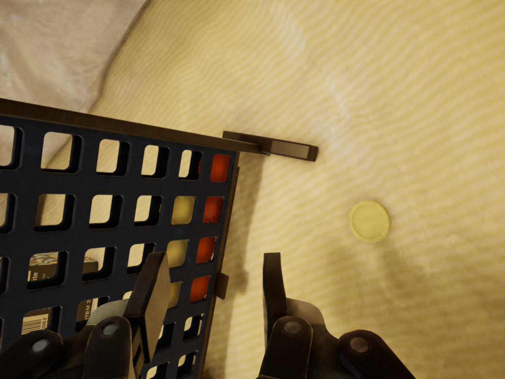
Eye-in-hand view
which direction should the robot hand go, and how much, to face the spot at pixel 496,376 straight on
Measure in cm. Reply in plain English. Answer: Slide 16.7 cm to the right and 10.7 cm down.
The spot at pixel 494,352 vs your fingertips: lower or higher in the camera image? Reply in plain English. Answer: In the camera image, the spot at pixel 494,352 appears lower than the fingertips.
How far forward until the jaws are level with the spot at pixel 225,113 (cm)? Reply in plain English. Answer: Close to 26.2 cm.
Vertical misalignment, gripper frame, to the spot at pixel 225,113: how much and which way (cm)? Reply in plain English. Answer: Jog 0.5 cm up.
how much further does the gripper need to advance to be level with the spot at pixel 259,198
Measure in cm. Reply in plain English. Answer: Still 19.5 cm.
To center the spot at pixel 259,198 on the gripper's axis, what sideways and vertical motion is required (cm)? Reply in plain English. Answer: The alignment correction needed for the spot at pixel 259,198 in gripper coordinates is 2.2 cm to the right and 6.0 cm down.
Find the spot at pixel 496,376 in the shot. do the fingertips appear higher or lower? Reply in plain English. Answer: The fingertips are higher in the shot.
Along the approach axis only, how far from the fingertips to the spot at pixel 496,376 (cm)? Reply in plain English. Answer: 3.7 cm more.
